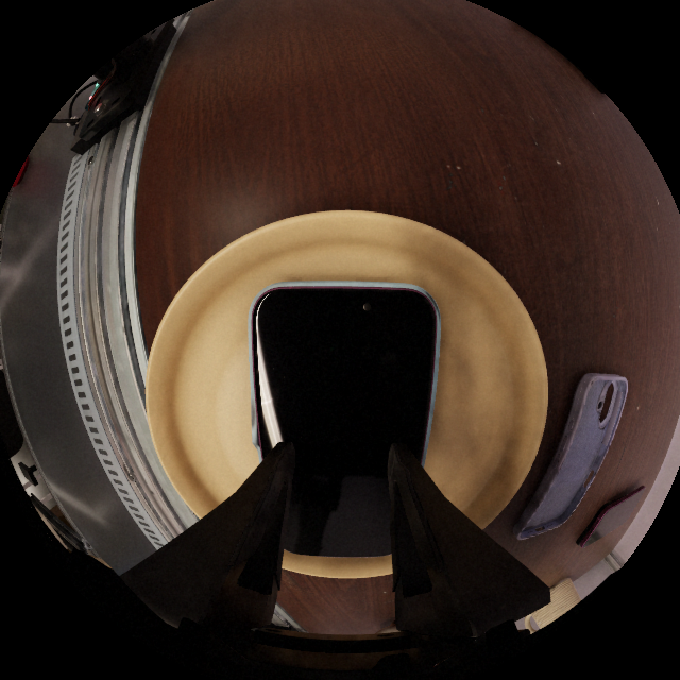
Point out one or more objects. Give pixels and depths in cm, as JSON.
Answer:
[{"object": "light blue phone case", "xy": [329, 283], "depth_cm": 9.1}, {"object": "lavender phone case", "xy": [553, 493], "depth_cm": 12.4}]

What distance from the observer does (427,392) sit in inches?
3.64

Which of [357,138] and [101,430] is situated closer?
[357,138]

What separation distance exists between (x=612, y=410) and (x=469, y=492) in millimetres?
155

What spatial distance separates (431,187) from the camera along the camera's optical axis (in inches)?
4.08

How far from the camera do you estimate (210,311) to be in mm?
101

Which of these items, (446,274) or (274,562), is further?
(446,274)

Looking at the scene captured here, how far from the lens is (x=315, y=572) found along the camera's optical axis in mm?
108

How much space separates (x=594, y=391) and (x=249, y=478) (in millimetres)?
218

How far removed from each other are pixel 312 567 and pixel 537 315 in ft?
0.67

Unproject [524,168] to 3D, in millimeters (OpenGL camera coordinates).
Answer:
(113, 105, -97)

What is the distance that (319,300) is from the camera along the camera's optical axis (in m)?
0.09

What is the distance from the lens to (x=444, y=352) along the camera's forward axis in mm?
108

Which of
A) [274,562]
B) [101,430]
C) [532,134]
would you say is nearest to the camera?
[274,562]

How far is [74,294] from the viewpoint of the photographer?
0.391 ft

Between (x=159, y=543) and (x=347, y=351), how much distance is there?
29.9 centimetres

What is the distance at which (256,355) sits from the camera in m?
0.09

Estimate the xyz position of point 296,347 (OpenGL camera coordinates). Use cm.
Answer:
(-1.6, -0.3, -9.1)
